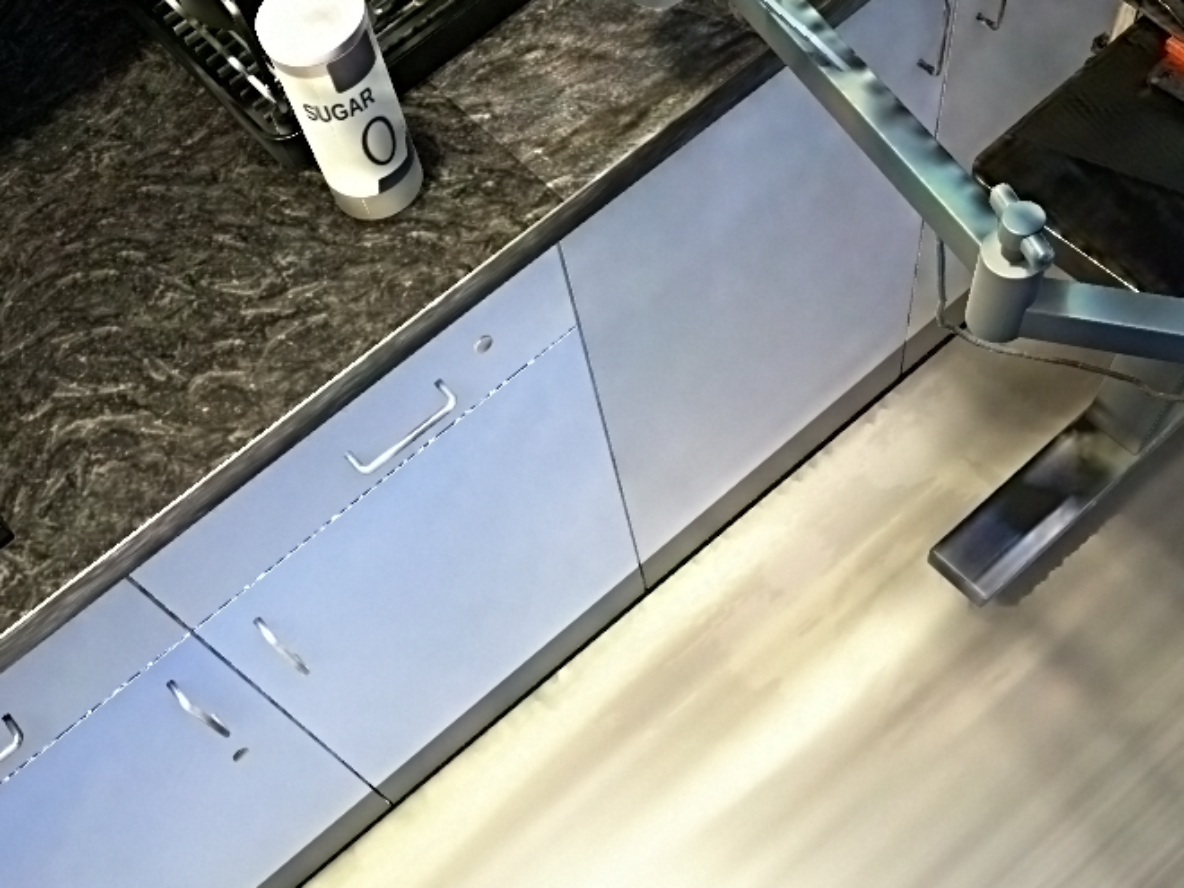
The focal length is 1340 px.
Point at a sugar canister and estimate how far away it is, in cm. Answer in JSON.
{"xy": [379, 176], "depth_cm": 102.5}
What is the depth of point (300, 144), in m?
1.075
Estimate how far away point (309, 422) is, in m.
1.030
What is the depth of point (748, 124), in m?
1.161
